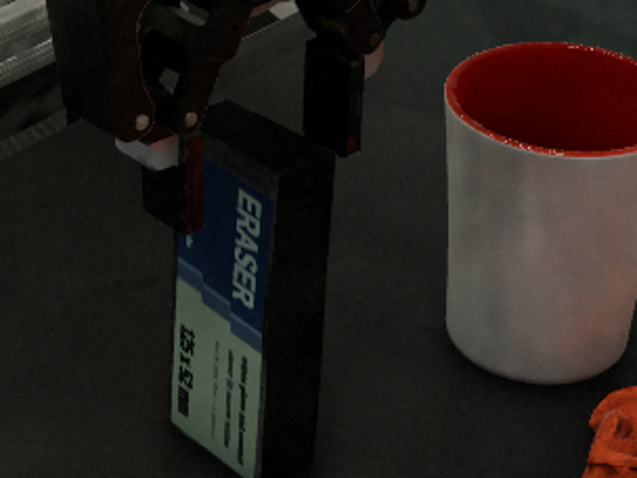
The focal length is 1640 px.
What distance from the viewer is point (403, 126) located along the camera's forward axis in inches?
32.15

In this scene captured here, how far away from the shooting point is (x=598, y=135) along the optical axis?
66.0cm

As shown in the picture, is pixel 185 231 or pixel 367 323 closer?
pixel 185 231

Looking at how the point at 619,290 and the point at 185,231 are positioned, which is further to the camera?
the point at 619,290

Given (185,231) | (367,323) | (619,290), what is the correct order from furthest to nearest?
(367,323) → (619,290) → (185,231)

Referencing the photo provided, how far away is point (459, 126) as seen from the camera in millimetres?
600

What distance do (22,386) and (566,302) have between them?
211 millimetres

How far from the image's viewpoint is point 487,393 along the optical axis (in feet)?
2.103

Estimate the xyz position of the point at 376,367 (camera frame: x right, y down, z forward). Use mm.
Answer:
(23, 51, 652)

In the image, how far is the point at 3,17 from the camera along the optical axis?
88.3cm

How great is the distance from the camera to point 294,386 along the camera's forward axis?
0.576m

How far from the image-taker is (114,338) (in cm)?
66.4

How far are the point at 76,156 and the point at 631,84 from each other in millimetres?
277

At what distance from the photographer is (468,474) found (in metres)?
0.601

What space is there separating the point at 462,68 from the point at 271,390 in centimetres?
15.1

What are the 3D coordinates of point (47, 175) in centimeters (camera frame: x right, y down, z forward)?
(-12.6, -3.0, 76.8)

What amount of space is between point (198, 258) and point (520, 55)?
0.165m

